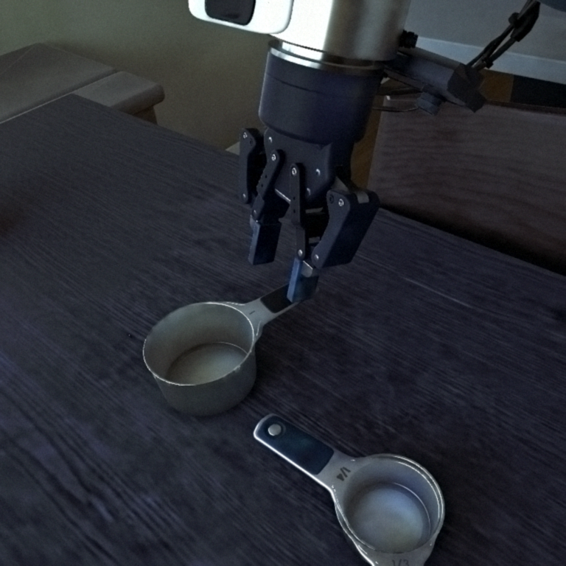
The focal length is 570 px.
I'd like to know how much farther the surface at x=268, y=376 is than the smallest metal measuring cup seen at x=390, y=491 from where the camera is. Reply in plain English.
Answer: Around 3.5 in, I think.
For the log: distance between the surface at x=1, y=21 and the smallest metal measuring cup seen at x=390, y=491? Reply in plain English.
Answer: Around 57.8 in.
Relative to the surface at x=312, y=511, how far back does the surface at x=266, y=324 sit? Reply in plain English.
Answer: 5.3 in.
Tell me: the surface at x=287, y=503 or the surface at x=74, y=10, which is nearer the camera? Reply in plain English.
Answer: The surface at x=287, y=503, I think.
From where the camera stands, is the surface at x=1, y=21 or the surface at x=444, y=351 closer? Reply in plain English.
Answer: That's the surface at x=444, y=351.
